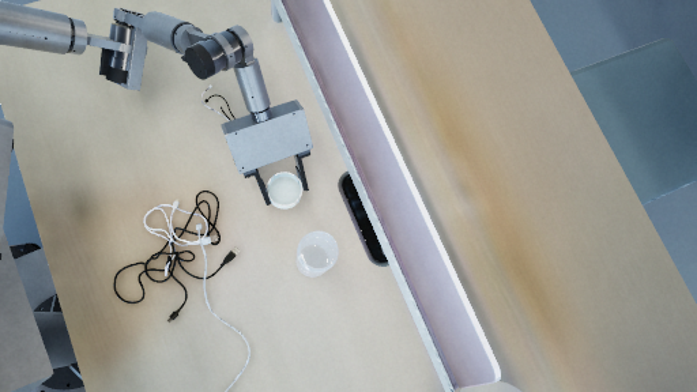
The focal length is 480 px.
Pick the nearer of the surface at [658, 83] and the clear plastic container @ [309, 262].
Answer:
The clear plastic container @ [309, 262].
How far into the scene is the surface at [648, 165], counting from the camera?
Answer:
144 centimeters.
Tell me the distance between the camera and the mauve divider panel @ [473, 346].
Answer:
68 centimeters.
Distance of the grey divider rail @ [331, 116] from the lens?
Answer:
92 centimeters.
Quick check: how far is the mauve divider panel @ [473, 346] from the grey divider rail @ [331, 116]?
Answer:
48 centimeters.
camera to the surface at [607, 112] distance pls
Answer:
146 centimeters.
